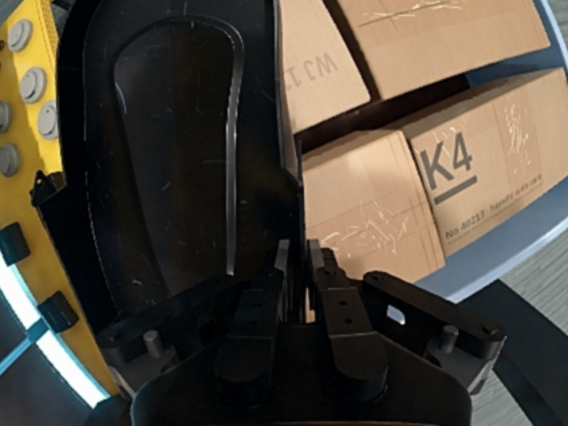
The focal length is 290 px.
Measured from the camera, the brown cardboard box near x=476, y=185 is 272 millimetres away.
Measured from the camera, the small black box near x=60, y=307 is 623 millimetres away.
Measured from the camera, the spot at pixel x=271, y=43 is 135 millimetres away.
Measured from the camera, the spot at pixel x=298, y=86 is 246 millimetres away.
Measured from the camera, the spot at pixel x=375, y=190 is 267 millimetres away.
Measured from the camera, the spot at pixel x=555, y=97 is 239 millimetres away.
